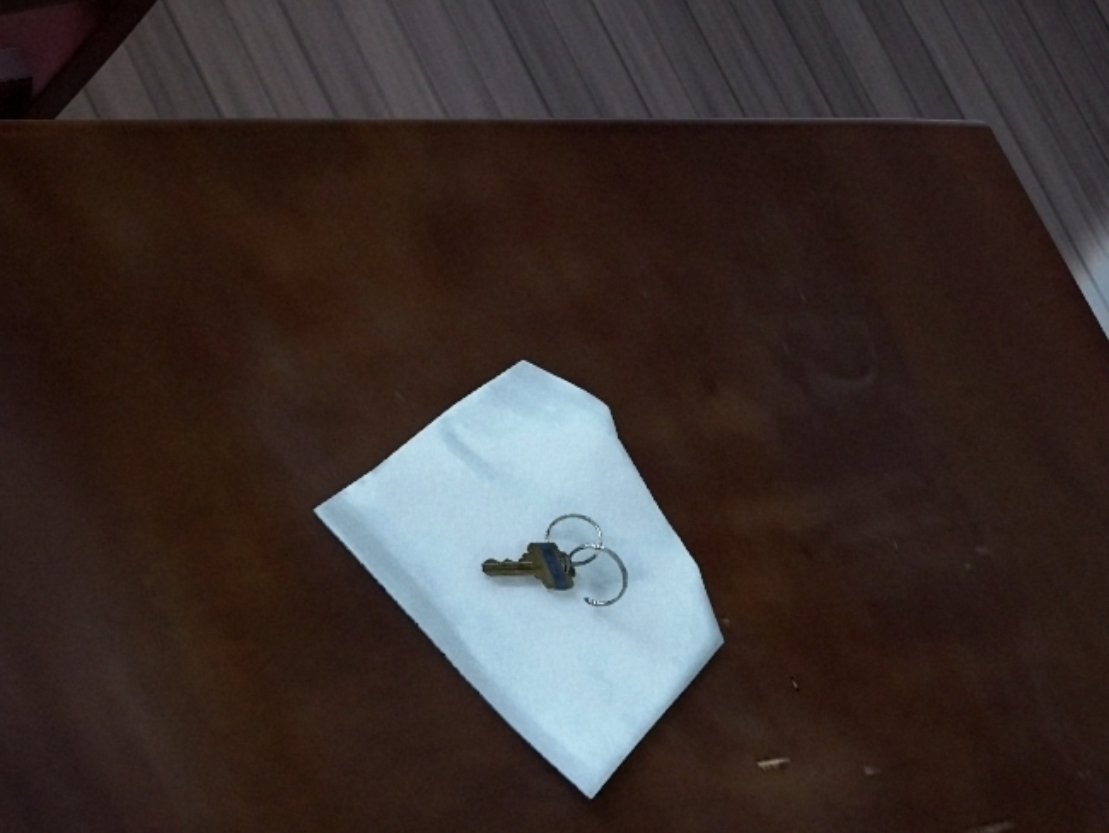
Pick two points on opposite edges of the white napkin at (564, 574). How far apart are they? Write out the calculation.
Real span ≈ 14.3 cm
Edges: (429, 425), (676, 698)
Span in the image = √((676 - 429)² + (698 - 425)²) = 368 px
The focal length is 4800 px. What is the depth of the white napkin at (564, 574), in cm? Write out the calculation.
Depth = focal length × real span / span in the image = 4800 × 14.3 / 368 = 186.5 cm
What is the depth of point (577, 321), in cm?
195.5
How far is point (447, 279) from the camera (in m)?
1.91
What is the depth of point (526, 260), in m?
1.95
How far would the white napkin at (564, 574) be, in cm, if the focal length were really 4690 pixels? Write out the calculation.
Depth = focal length × real span / span in the image = 4690 × 14.3 / 368 = 182.2 cm
